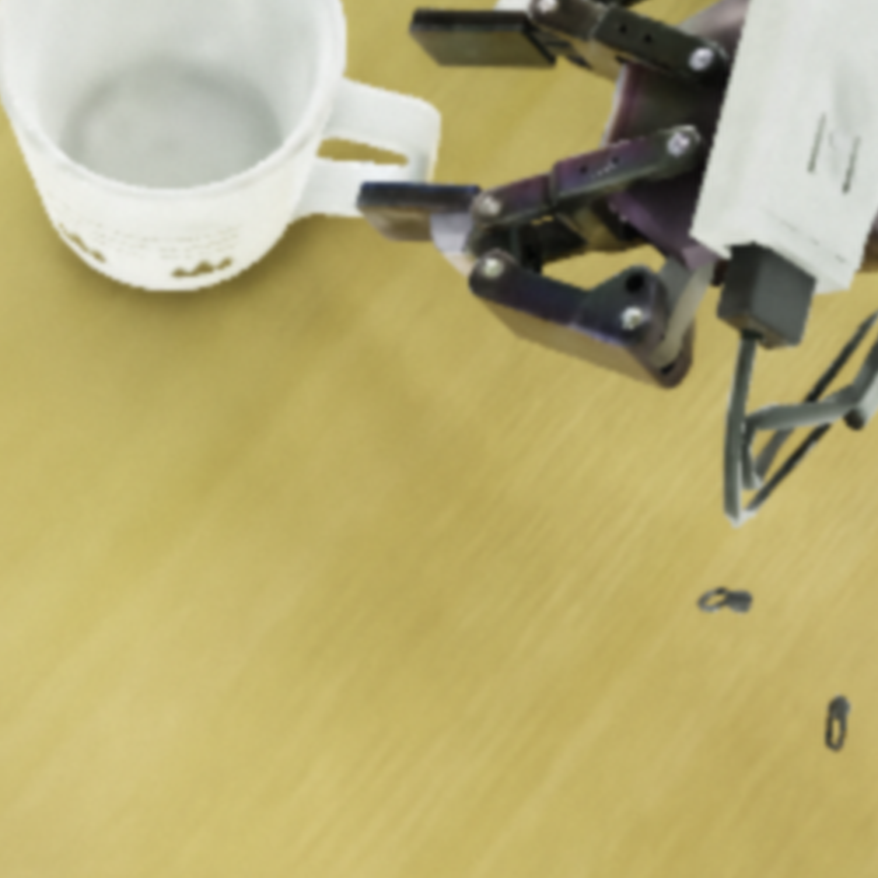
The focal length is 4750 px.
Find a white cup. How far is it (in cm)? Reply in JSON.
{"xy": [152, 110], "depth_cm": 136.0}
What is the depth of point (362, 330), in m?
1.340
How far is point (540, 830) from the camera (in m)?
1.273
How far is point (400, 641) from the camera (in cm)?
129.7
